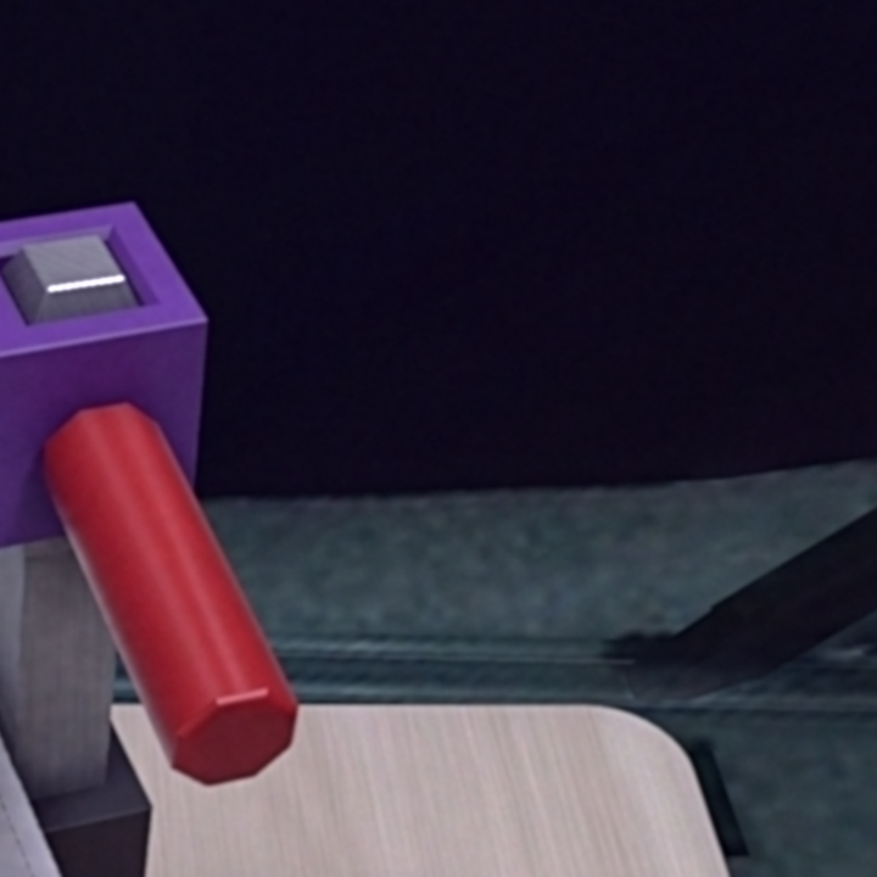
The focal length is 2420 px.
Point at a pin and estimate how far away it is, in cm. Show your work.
Pixel: (111, 480)
Opposite edges: (107, 624), (227, 564)
Span in pixels = sqrt((227 - 107)**2 + (624 - 564)**2) = 134 px
Physical span ~ 1.5 cm
Depth = focal length * physical span / span in pixels = 2420 * 1.5 / 134 = 27.1 cm
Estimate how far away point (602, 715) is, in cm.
65.5
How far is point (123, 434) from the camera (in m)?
0.281
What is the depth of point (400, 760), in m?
0.635
